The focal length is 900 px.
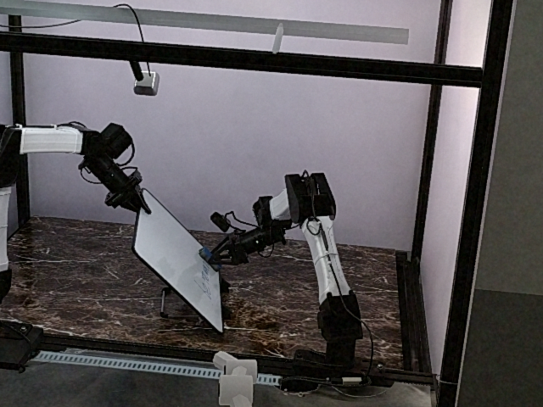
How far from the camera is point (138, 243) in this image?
203.1 cm

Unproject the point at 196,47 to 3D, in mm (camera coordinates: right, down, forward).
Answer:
(-126, -261, 1516)

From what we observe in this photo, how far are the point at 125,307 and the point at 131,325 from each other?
9.4 centimetres

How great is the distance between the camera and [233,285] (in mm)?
2375

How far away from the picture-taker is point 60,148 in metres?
2.05

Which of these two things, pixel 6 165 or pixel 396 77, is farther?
pixel 6 165

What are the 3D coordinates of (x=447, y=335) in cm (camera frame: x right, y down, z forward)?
(31.8, 23.9, 163.4)

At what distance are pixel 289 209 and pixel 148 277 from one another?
512mm

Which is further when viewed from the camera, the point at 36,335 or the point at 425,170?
the point at 425,170

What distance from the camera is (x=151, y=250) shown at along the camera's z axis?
2.07 metres

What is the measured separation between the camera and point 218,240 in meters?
2.66

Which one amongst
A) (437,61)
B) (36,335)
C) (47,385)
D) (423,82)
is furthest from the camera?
(437,61)

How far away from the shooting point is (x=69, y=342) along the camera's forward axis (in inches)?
80.58

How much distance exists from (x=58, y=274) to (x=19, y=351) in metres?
0.45

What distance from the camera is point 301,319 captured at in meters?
2.21

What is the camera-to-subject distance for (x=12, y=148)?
192.4 cm

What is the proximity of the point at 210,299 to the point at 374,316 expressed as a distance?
413 mm
